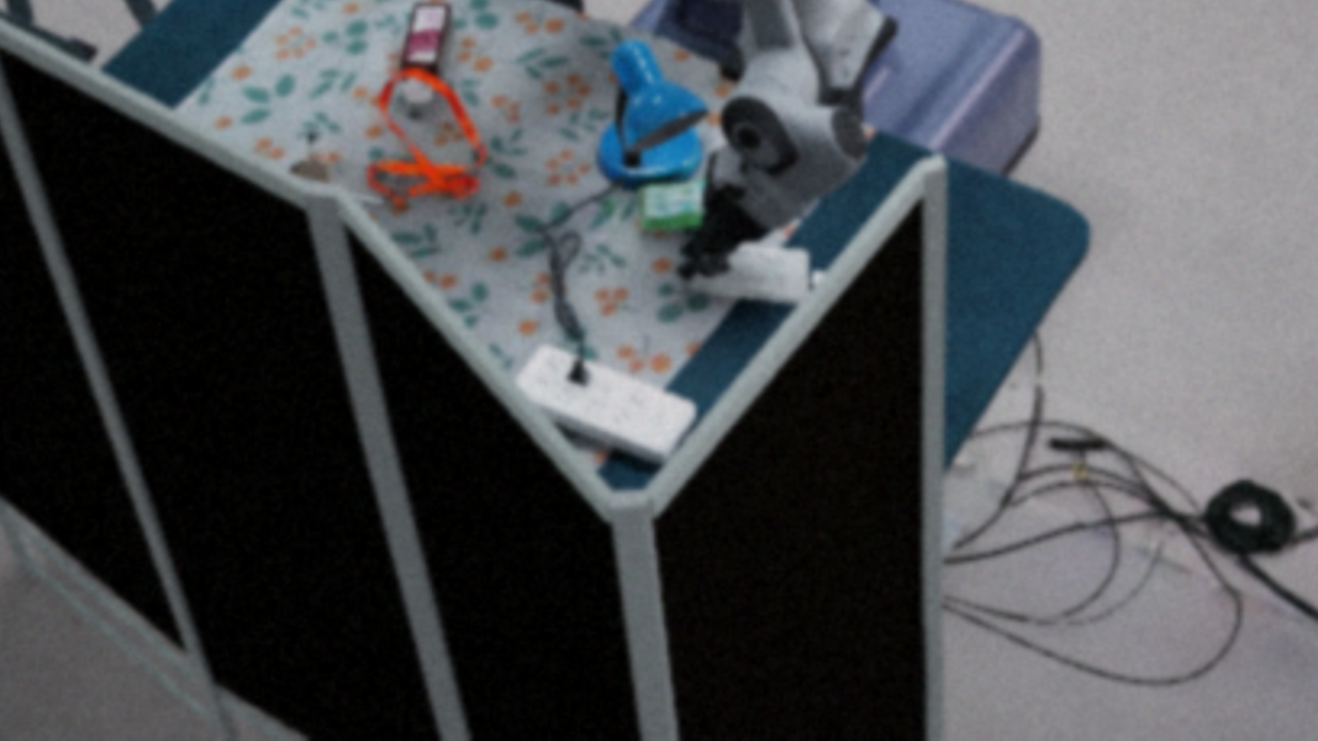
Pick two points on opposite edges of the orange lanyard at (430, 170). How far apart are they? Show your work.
Physical size ≈ 14.2 cm
Opposite edges: (368, 170), (470, 170)
Apparent size = 470 - 368 = 102 px
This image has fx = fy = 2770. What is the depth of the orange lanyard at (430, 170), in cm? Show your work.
Depth = focal length · physical size / apparent size = 2770 · 14.2 / 102 = 385.6 cm
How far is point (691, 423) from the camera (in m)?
3.487
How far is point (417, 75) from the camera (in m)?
3.877
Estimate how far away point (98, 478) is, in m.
3.702
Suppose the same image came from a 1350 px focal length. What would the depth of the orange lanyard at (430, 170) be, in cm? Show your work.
Depth = focal length · physical size / apparent size = 1350 · 14.2 / 102 = 187.9 cm
